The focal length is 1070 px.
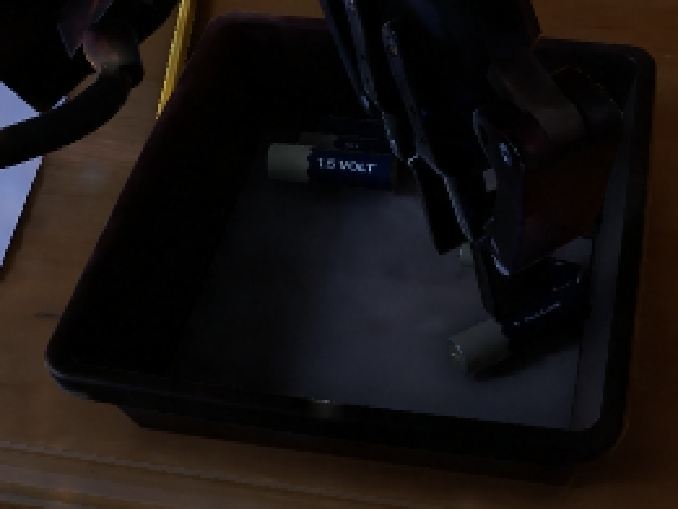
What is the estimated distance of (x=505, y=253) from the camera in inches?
10.71

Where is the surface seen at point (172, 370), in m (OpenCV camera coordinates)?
(-0.056, 0.039, 0.376)

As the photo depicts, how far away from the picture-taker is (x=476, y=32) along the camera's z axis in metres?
0.238

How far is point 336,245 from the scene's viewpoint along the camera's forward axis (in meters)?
0.403

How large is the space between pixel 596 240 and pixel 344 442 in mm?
126

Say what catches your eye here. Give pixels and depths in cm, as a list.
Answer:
- battery (351,146): 42.1 cm

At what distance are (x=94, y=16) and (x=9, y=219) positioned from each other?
11.58 inches

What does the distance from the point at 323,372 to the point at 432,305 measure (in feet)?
0.150

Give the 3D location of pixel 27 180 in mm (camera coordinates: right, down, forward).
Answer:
(-123, -30, 444)

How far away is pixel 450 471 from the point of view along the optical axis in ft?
1.114

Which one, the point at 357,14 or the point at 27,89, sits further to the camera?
the point at 357,14

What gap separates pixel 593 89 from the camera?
23.5cm

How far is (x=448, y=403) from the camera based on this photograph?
0.354 m

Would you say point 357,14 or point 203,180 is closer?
point 357,14

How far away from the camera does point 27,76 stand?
16.8 cm

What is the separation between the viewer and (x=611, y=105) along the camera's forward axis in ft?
0.762

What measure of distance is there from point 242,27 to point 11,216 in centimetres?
11.6
